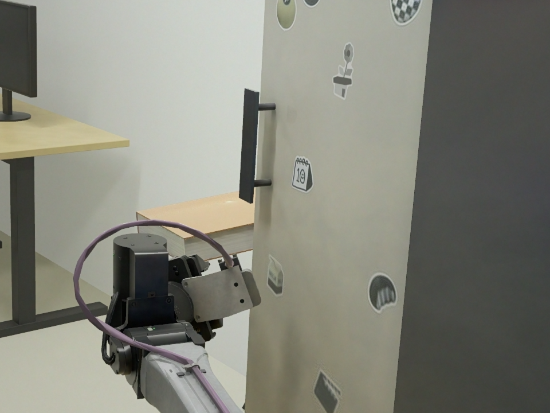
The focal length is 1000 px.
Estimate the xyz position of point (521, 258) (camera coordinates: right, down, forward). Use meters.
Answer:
(0.211, 0.044, 0.858)

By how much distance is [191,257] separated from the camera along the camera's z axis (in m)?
1.16

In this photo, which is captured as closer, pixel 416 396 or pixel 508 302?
pixel 508 302

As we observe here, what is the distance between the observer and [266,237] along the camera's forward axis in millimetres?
1258

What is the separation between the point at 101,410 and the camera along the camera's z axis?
3.24 m

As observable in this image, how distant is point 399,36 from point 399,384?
0.34 m

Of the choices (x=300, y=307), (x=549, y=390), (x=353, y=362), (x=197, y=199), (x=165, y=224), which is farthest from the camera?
(x=197, y=199)

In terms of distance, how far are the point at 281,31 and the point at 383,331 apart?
37.9cm

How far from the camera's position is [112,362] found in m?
1.00

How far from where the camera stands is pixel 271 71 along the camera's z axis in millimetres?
1210

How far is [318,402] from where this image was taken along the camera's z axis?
1.18m

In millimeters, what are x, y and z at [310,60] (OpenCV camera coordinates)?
(40, -165, 1131)

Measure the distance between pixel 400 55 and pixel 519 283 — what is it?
26.2 cm

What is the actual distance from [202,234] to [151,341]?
121mm

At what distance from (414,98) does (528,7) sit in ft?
0.58

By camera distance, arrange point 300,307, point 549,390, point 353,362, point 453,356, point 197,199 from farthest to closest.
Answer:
point 197,199
point 300,307
point 353,362
point 453,356
point 549,390

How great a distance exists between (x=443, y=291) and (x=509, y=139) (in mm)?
163

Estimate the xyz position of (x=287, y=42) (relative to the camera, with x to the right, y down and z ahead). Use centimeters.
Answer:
(1.4, -19.2, 117.3)

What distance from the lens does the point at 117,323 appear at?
1.06 m

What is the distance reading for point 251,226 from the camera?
1.36 metres

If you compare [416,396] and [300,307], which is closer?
[416,396]

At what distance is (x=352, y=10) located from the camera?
1051 mm
